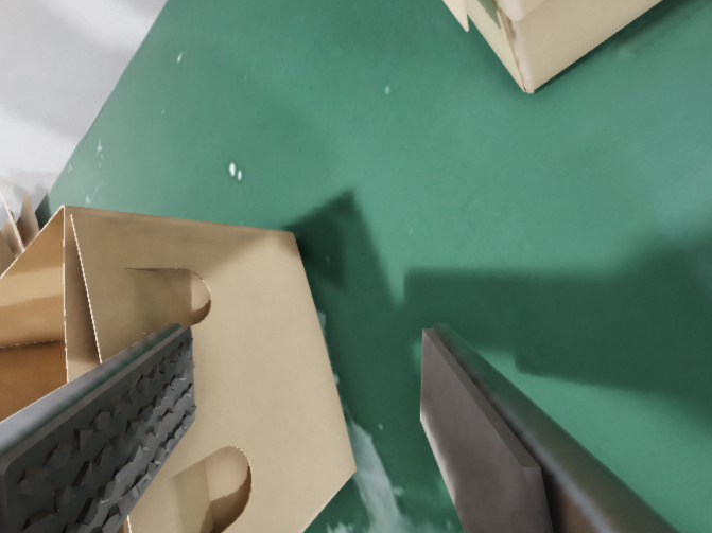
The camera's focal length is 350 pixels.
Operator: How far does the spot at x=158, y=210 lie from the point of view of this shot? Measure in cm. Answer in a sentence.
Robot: The spot at x=158, y=210 is at a depth of 23.3 centimetres.
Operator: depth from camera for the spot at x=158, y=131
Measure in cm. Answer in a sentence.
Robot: The camera is separated from the spot at x=158, y=131 by 23.3 centimetres.
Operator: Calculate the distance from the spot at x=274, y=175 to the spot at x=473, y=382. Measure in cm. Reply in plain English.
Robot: Straight-line distance, the spot at x=274, y=175 to the spot at x=473, y=382: 14.5 centimetres.
